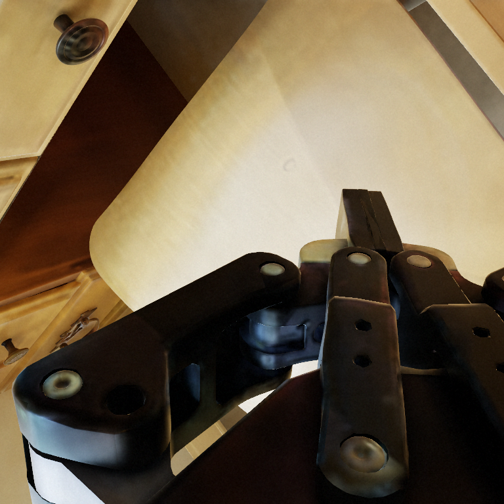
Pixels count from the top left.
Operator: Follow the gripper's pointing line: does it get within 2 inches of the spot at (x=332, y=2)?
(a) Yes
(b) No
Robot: a
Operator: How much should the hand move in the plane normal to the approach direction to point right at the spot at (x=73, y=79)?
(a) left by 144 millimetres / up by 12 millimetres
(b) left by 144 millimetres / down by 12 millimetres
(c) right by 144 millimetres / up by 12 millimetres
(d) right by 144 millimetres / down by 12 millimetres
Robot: b
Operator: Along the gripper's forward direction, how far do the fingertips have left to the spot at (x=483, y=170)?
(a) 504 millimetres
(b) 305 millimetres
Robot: b
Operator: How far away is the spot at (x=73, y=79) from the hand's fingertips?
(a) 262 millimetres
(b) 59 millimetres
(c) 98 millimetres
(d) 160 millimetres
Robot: a
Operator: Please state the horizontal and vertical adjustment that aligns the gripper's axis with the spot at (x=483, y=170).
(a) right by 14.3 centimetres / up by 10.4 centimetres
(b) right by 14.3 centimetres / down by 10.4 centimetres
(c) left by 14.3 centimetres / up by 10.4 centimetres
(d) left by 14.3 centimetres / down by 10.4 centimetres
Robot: b
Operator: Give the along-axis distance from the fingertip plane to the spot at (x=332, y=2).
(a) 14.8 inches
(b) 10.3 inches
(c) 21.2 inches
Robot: a
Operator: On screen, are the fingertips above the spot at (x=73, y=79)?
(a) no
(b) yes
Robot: a
